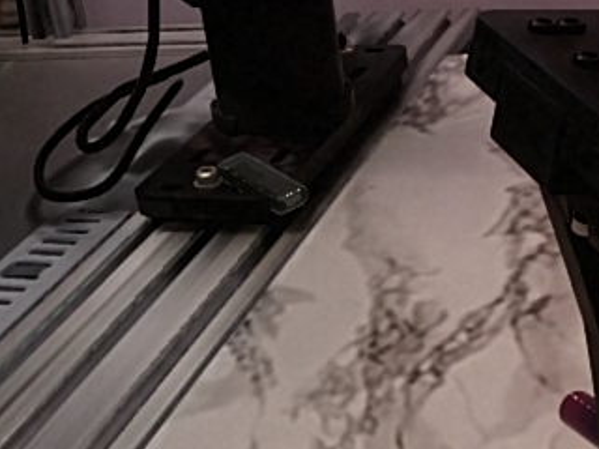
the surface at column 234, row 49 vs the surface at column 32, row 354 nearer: The surface at column 32, row 354
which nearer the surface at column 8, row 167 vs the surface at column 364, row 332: The surface at column 364, row 332
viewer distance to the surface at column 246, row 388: 41.7 centimetres
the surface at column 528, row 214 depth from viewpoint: 50.9 centimetres
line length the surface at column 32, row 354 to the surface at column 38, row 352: 0.2 centimetres
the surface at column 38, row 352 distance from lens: 46.0 centimetres
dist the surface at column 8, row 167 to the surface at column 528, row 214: 28.0 centimetres
